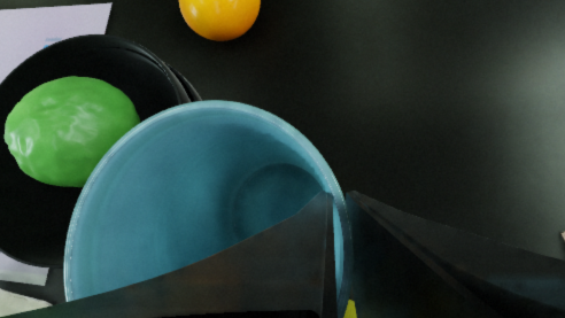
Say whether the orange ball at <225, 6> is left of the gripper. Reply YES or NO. YES
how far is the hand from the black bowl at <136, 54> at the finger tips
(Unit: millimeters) 225 millimeters
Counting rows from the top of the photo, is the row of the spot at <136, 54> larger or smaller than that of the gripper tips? smaller
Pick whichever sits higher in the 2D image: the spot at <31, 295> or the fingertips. the fingertips
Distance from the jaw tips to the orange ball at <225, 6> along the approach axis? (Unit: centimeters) 22.1 centimeters
